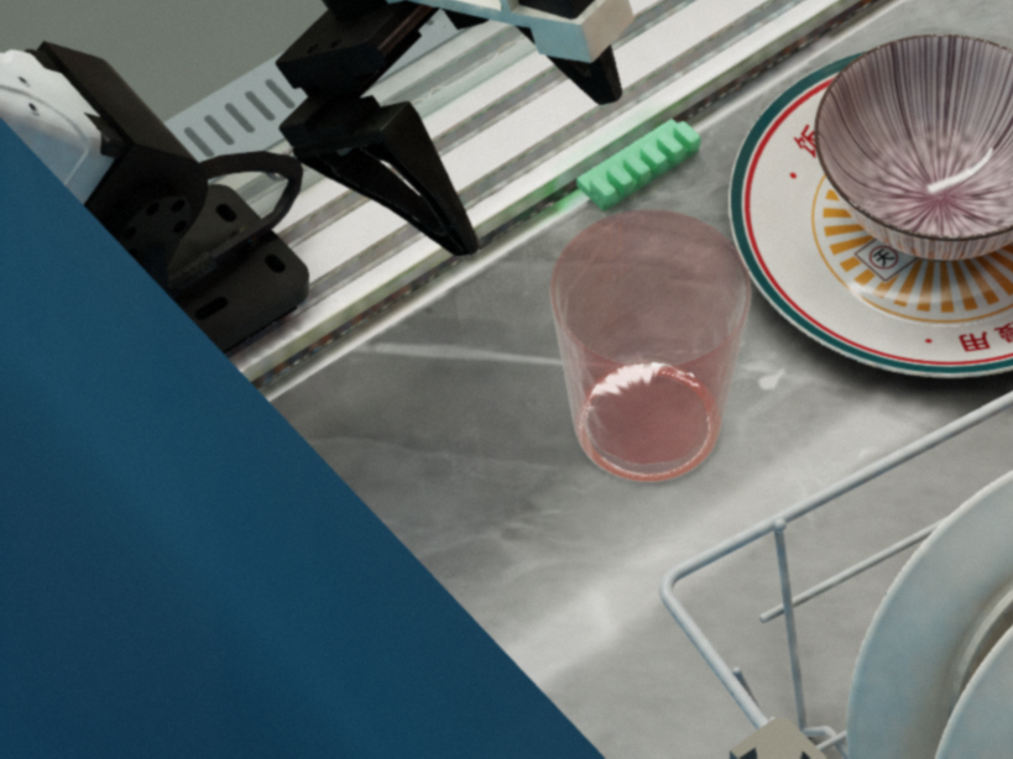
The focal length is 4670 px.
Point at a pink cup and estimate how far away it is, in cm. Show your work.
Position in the image: (668, 330)
Opposite edges: (650, 210), (650, 481)
Apparent size = 481 − 210 = 271 px
Actual size ≈ 11.4 cm
Depth = focal length × actual size / apparent size = 4670 × 11.4 / 271 = 196.5 cm
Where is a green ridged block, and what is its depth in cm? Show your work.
Position in the image: (680, 139)
Opposite edges: (588, 196), (693, 129)
Apparent size = √((693 − 588)² + (196 − 129)²) = 125 px
Actual size ≈ 5.5 cm
Depth = focal length × actual size / apparent size = 4670 × 5.5 / 125 = 205.5 cm
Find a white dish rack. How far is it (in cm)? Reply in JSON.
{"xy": [954, 428], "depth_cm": 180.2}
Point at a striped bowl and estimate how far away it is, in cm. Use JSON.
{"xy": [977, 177], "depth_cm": 200.1}
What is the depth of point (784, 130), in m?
2.026
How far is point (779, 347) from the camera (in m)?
1.970
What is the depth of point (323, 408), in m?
1.948
